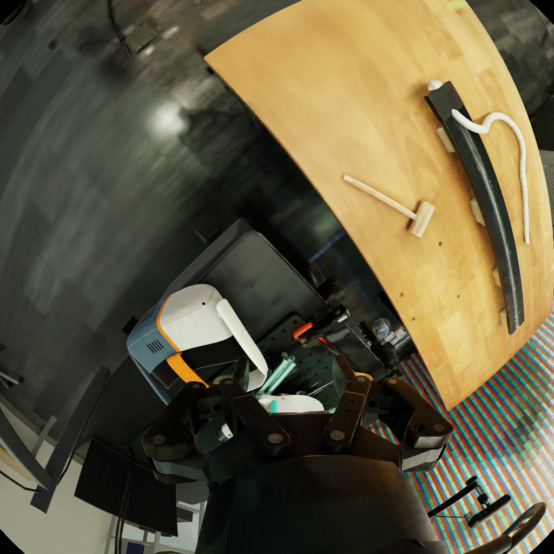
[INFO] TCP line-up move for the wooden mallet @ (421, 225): 23.9 centimetres to the right, then 12.6 centimetres up.
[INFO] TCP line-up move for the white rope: 30.5 centimetres to the right, then 29.9 centimetres up.
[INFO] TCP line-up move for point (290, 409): 1.4 centimetres to the right, then 20.4 centimetres down.
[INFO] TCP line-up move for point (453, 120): 27.8 centimetres to the right, then 30.4 centimetres up.
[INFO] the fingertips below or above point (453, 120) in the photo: Below.
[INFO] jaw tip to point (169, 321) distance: 19.5 centimetres.
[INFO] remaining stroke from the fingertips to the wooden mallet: 22.2 centimetres.
